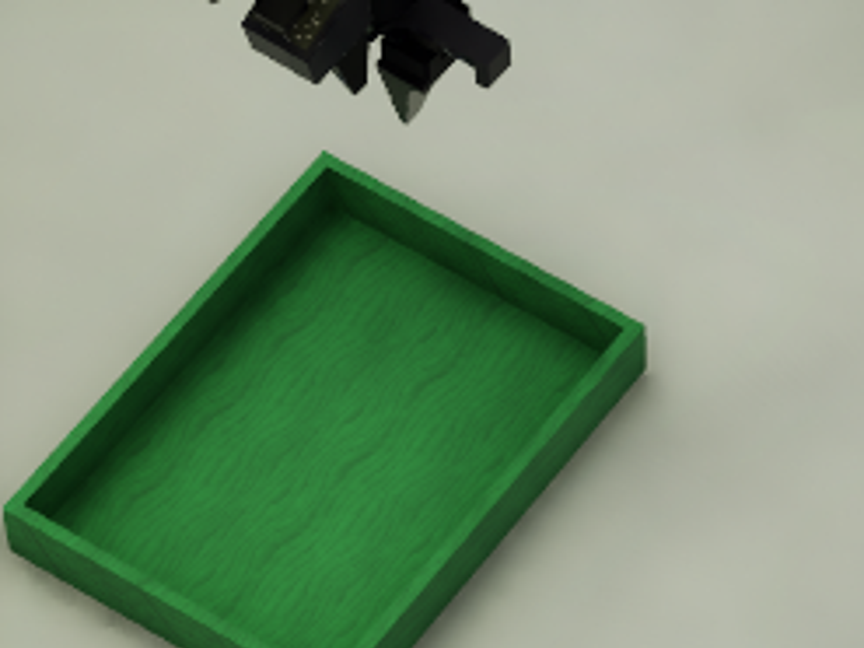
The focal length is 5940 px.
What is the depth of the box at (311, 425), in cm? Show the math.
Physical span ~ 22.0 cm
Edge pixels: (178, 313), (480, 567)
Span in the image = sqrt((480 - 178)**2 + (567 - 313)**2) = 395 px
Depth = focal length * physical span / span in the image = 5940 * 22.0 / 395 = 330.8 cm
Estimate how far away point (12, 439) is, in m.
3.170
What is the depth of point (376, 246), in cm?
324.0
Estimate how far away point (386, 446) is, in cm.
316.7
